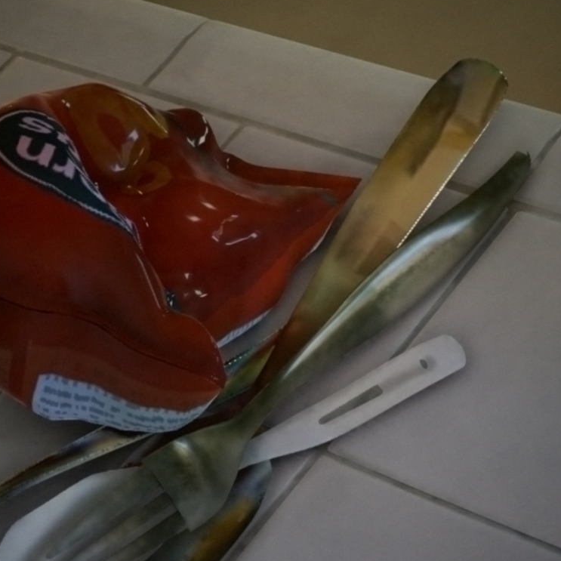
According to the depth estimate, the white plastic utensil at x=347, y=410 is 64.6 cm from the camera.
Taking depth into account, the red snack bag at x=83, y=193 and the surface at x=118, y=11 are 19.5 cm apart.
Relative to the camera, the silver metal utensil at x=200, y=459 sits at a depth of 62.3 cm.
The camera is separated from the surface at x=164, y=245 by 67.3 cm.
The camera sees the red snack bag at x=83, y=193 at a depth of 64.2 cm.
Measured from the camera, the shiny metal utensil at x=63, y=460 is 65.5 cm away.
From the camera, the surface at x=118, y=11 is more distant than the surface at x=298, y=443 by 18.0 cm.
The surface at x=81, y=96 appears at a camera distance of 69.2 cm.
